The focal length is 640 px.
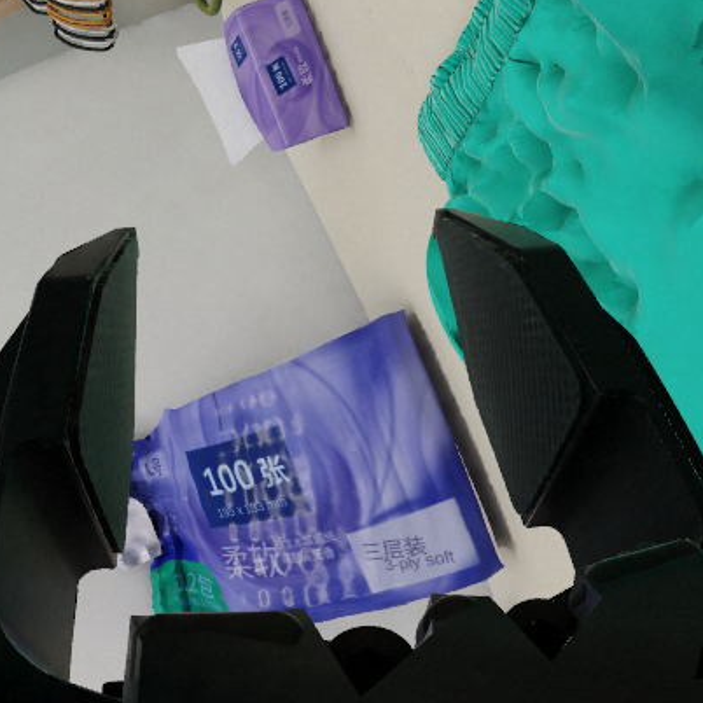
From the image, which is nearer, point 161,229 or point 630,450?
point 630,450

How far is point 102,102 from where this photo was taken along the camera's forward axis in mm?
760

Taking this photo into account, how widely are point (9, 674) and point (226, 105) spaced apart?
0.525 m

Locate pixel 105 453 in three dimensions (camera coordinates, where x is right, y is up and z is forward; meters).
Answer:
(-0.028, -0.013, 0.070)

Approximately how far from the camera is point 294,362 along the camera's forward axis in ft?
1.817

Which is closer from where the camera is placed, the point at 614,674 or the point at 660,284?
the point at 614,674

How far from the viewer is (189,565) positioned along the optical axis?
2.068 feet

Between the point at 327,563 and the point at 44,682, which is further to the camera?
the point at 327,563

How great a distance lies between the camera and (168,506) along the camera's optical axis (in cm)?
63.4

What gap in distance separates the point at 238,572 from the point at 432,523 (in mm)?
192

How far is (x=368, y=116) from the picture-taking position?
44.7 centimetres

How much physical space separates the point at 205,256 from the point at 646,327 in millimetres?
590

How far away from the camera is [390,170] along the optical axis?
45.6 centimetres

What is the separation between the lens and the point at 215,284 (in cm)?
72.6

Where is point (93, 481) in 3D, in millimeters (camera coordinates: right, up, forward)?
(-27, -15, 63)

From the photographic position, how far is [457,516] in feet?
1.696

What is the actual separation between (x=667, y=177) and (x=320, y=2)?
1.083 ft
